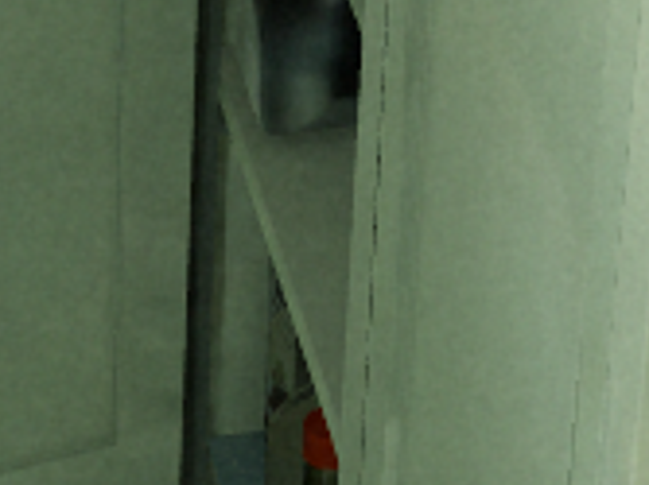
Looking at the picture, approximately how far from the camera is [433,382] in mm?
3023

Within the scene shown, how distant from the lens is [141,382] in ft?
12.056

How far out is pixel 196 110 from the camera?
11.797 ft

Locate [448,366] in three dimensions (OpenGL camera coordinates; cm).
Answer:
(6.0, -6.0, -298.4)

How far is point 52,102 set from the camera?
11.546 ft

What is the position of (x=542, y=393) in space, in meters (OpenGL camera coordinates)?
(0.098, -0.068, -2.793)

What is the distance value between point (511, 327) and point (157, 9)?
70.7 cm

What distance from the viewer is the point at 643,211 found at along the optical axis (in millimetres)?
2543

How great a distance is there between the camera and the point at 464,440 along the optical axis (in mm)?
2967

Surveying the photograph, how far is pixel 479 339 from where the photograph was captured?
2.909 meters

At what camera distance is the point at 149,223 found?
3.600m

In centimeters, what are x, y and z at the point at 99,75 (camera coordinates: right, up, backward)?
(-12.8, 9.5, -352.1)

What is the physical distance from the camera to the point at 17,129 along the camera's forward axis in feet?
11.550
